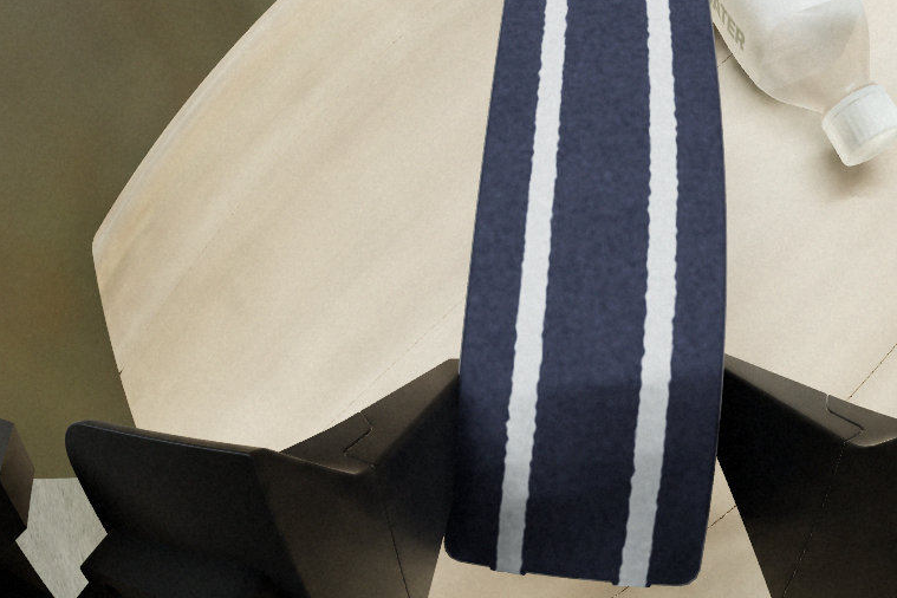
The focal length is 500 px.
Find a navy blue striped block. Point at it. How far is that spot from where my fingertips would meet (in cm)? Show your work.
Where the fingertips would meet: pixel (578, 379), depth ≈ 10.9 cm
Navy blue striped block: pixel (636, 121), depth ≈ 9.8 cm
Ahead = object depth - fingertip depth = 9.8 - 10.9 = -1.1 cm
Right of the fingertips ≈ 1.1 cm
Down from the fingertips ≈ -5.4 cm
Straight-line distance = √(ahead² + right² + down²) = √((-1.1)² + 1.1² + (-5.4)²) = 5.6 cm
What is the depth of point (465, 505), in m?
0.089
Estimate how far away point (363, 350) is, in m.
0.239
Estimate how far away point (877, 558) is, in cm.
4.5
